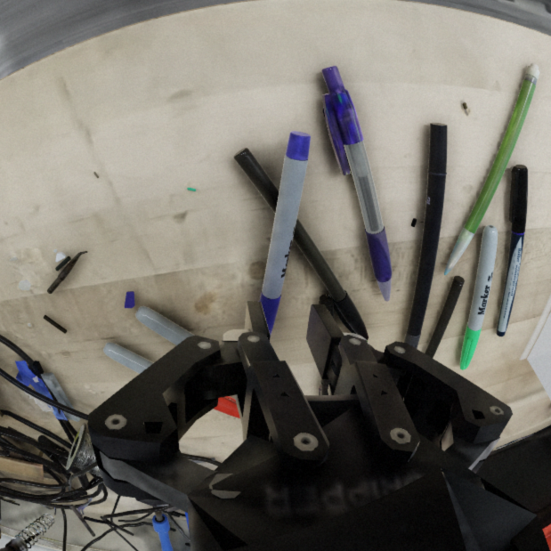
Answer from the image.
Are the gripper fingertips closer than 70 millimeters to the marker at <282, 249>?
Yes.
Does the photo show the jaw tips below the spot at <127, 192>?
Yes.
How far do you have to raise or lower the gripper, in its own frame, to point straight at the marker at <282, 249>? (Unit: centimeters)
Up by 3.6 centimeters.
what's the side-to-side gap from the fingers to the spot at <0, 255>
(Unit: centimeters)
Left by 18.0 centimeters.
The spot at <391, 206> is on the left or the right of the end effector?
Right.
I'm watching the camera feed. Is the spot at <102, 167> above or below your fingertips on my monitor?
Above.
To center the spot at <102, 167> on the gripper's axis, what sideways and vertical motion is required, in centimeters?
Left by 9.4 centimeters / up by 7.9 centimeters.
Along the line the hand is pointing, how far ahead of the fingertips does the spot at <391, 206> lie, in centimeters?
1.9 centimeters.
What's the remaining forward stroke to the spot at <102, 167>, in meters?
0.017 meters.
